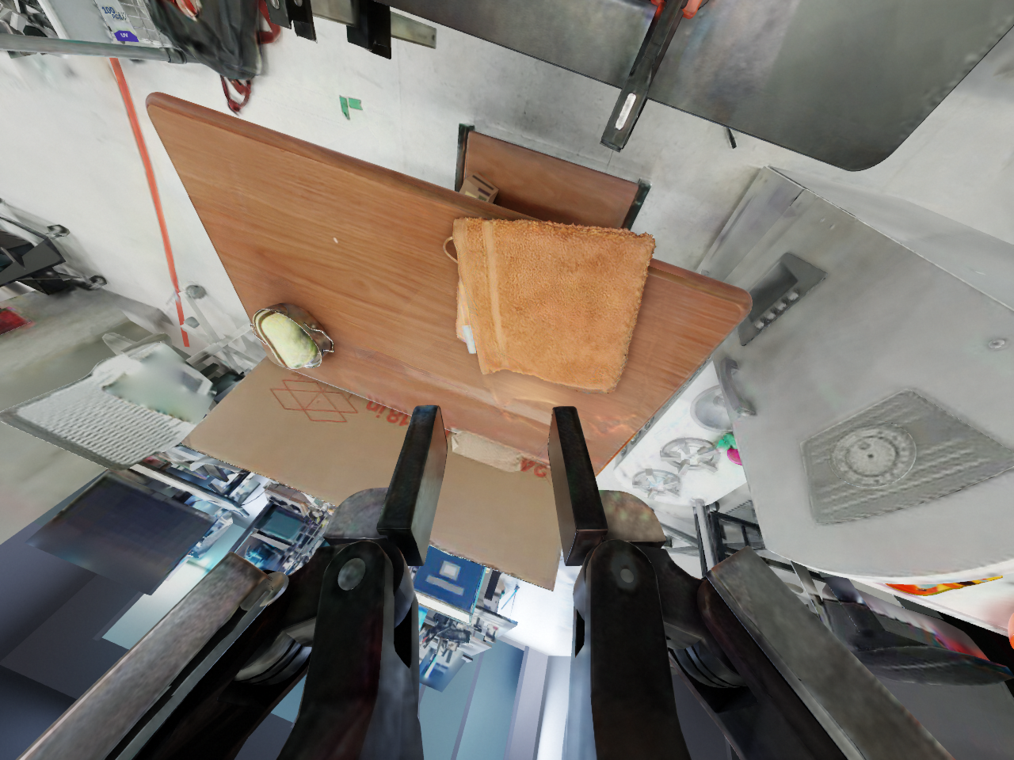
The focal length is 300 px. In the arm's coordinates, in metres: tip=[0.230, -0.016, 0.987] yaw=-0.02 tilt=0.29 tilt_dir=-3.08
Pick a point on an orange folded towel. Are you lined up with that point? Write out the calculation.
Orange folded towel: pixel (532, 317)
Going straight down, the gripper lands at: (613, 132)
Offset right in the image ≈ -0.032 m
Offset up in the image ≈ -0.096 m
Image right, in the arm's axes = (cos(yaw), sin(yaw)) = (cos(-0.02), sin(-0.02)) = (1.000, -0.020)
Image up, in the arm's axes = (-sin(yaw), cos(yaw)) = (0.020, 1.000)
Move = offset right × image right + offset up × image up = -0.032 × (1.000, -0.020) + (-0.096) × (0.020, 1.000) = (-0.034, -0.095) m
Target = tip + move = (0.230, -0.016) + (-0.034, -0.095) = (0.196, -0.111) m
Length of the move = √((-0.034)² + (-0.095)²) = 0.101 m
Lined up (within 0.02 m)? 0.101 ≥ 0.02, so no
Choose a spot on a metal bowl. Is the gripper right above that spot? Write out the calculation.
Metal bowl: pixel (320, 342)
Going straight down, the gripper lands at: (613, 132)
Offset right in the image ≈ -0.329 m
Offset up in the image ≈ -0.182 m
Image right, in the arm's axes = (cos(yaw), sin(yaw)) = (cos(-0.02), sin(-0.02)) = (1.000, -0.020)
Image up, in the arm's axes = (-sin(yaw), cos(yaw)) = (0.020, 1.000)
Move = offset right × image right + offset up × image up = -0.329 × (1.000, -0.020) + (-0.182) × (0.020, 1.000) = (-0.333, -0.175) m
Target = tip + move = (0.230, -0.016) + (-0.333, -0.175) = (-0.103, -0.191) m
Length of the move = √((-0.333)² + (-0.175)²) = 0.376 m
Lined up (within 0.02 m)? 0.376 ≥ 0.02, so no
